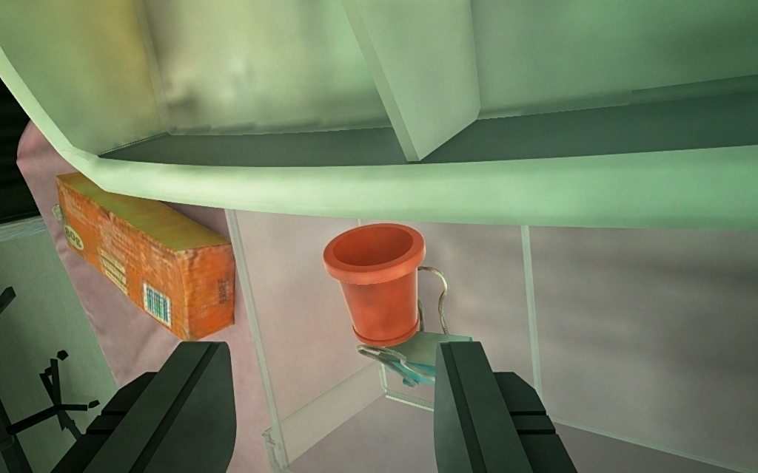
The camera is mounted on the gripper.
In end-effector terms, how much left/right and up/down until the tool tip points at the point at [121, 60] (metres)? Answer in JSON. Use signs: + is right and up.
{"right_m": -0.049, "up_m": 0.054}
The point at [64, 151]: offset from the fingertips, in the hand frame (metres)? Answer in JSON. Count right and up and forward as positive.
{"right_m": -0.060, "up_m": 0.036, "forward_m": 0.041}
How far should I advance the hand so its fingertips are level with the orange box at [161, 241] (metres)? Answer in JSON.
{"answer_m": 0.356}
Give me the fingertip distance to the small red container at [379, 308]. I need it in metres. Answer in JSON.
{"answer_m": 0.069}
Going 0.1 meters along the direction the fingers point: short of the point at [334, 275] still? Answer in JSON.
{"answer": false}
